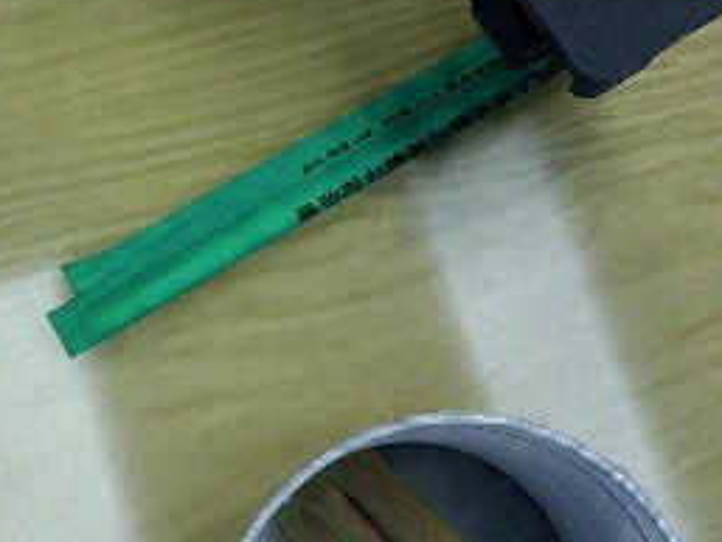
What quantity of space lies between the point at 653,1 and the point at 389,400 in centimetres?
14.7

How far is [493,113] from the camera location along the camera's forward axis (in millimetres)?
377

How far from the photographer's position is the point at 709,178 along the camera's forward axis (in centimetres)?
37.7

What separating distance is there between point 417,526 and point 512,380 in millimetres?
63

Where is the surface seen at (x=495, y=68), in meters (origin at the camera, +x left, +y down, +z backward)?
(-0.041, -0.061, -0.373)

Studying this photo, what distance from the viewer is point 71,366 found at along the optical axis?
14.12 inches

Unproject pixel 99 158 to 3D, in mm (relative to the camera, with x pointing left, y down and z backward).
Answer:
(76, -33, -369)

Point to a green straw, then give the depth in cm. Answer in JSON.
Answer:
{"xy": [91, 276], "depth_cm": 35.8}

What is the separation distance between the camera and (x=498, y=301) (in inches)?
14.46

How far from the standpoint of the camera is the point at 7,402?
356 millimetres

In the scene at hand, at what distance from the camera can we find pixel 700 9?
0.261m

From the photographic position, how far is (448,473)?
356 millimetres

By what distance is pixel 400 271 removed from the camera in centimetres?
36.7
